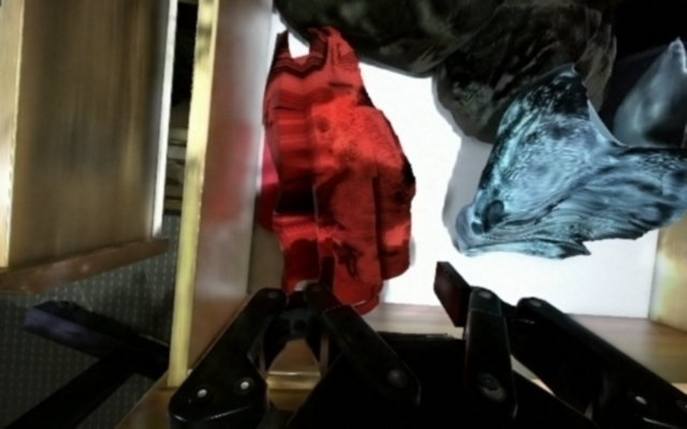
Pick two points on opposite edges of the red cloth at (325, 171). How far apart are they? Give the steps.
Real size ≈ 12.6 cm
Endpoints: (278, 176), (410, 164)
Size in the image = sqrt((410 - 278)^2 + (176 - 164)^2) = 133 px
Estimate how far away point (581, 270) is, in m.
0.36
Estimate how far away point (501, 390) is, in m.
0.07
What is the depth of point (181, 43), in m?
0.49
